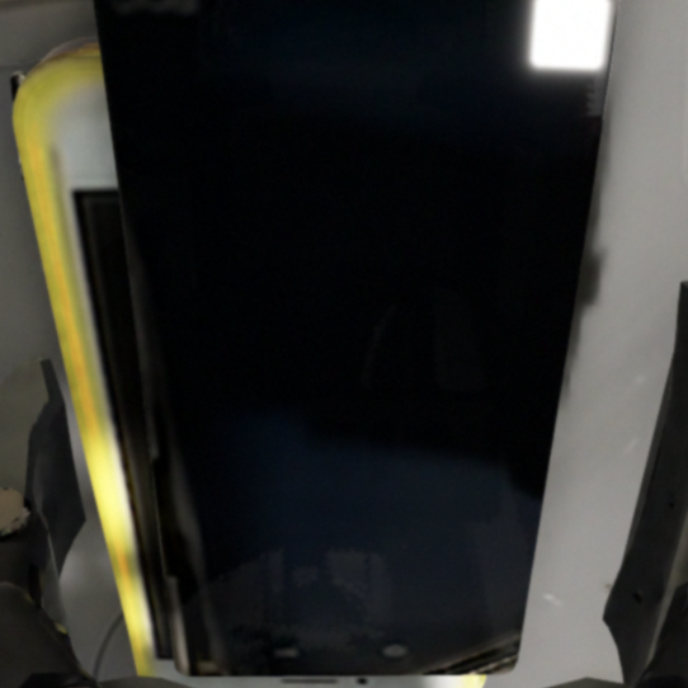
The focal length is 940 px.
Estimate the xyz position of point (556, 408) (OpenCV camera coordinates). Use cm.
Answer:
(3.5, 1.0, 15.3)

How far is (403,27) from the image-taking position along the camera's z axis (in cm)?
12.1

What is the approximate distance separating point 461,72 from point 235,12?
3.0cm

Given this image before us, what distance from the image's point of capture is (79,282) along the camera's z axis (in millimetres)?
147

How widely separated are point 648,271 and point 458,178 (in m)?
0.051

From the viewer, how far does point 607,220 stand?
0.160 metres

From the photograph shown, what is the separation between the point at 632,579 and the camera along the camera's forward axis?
0.137 meters

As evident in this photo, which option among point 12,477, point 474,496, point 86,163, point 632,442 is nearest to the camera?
point 12,477

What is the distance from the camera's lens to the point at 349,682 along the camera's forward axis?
20.0 centimetres

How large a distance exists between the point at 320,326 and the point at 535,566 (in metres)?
0.089

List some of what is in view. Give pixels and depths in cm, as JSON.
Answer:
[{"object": "black phone", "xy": [301, 164], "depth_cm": 13.1}]

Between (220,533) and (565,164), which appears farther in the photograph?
(220,533)

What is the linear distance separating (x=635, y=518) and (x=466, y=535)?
0.113 feet

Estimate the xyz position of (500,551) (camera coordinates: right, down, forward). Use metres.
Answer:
(0.028, 0.037, 0.170)

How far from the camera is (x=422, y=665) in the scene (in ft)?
0.609

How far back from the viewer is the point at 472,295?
0.466 ft

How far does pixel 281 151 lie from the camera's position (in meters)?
0.130
